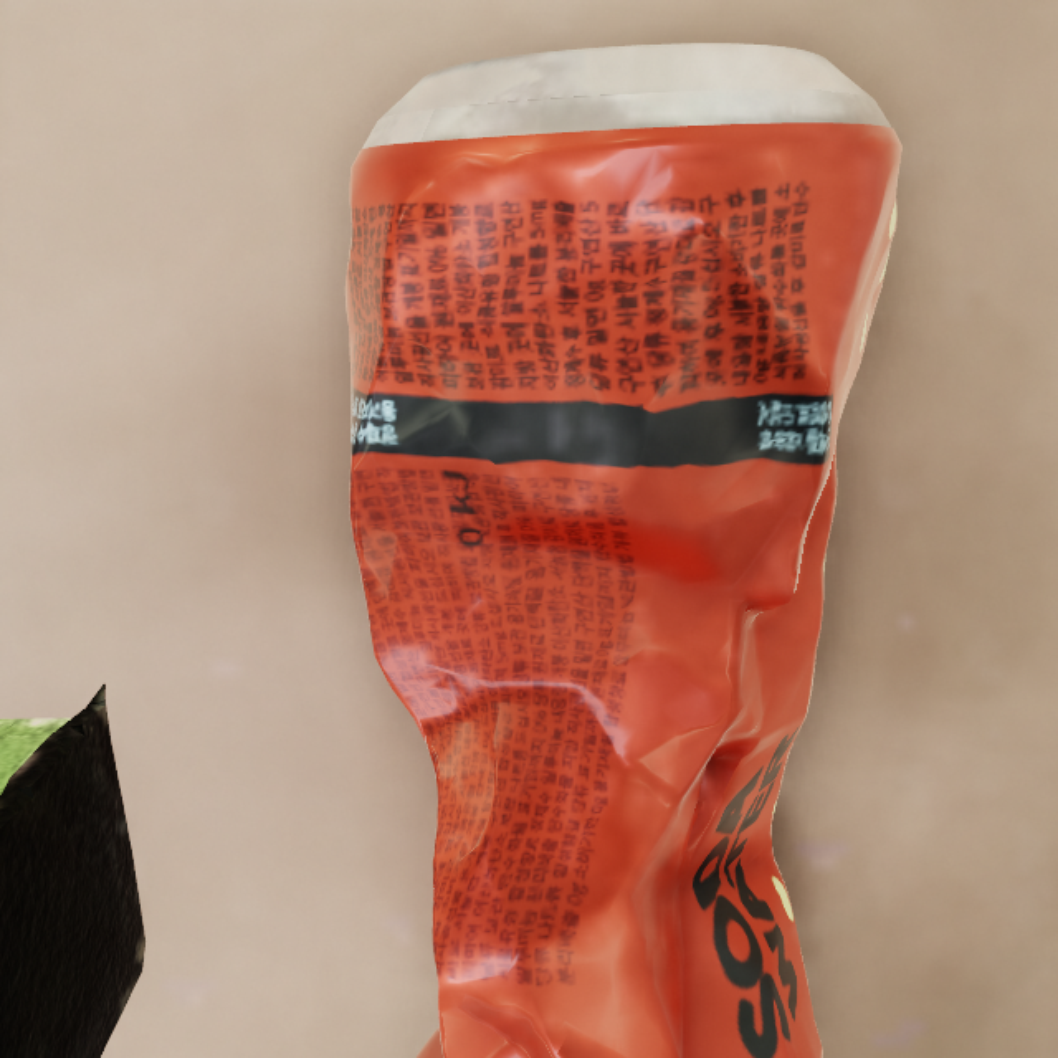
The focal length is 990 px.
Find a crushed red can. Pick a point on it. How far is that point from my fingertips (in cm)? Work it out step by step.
Where the fingertips would meet: pixel (669, 752), depth ≈ 8.6 cm
Crushed red can: pixel (549, 295), depth ≈ 7.9 cm
Ahead = object depth - fingertip depth = 7.9 - 8.6 = -0.7 cm
Right of the fingertips ≈ -1.1 cm
Down from the fingertips ≈ -3.8 cm
Total distance = sqrt(ahead^2 + right^2 + down^2) = sqrt((-0.7)^2 + (-1.1)^2 + (-3.8)^2) = 4.0 cm
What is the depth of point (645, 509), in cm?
8.9
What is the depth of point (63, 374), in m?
0.129
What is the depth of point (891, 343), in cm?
12.8
